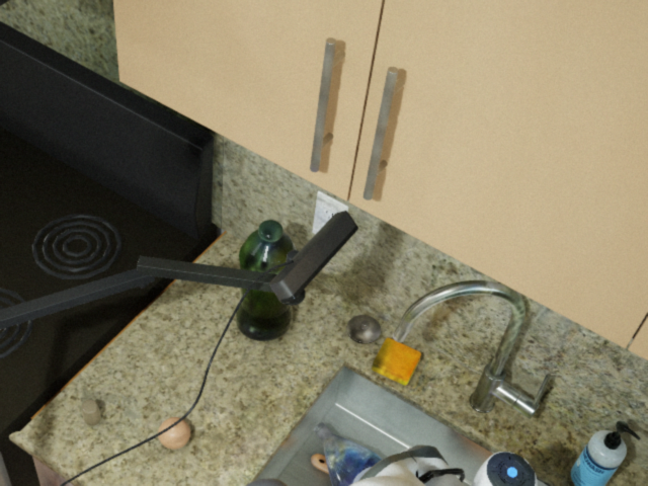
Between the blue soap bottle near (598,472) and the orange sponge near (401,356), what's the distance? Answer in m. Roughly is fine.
0.4 metres
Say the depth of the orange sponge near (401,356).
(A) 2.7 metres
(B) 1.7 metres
B
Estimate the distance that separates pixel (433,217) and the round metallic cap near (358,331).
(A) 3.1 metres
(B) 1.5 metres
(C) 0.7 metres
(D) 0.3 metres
C
